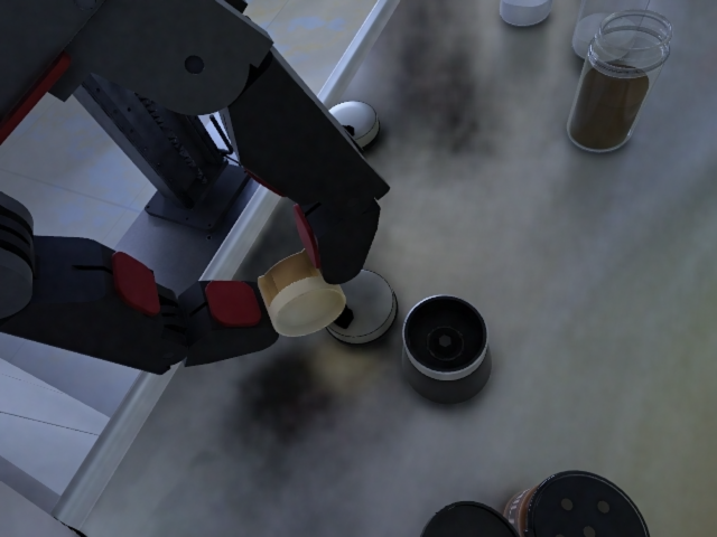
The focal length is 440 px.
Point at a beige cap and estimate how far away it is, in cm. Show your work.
Location: (309, 305)
Edges: (283, 259), (318, 329)
Span in pixels = √((318 - 283)² + (329 - 259)²) = 78 px
Actual span ≈ 5.2 cm
Distance = focal length × actual span / span in pixels = 440 × 5.2 / 78 = 29.3 cm
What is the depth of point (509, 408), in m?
0.285
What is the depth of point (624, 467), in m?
0.258
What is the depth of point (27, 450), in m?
0.501
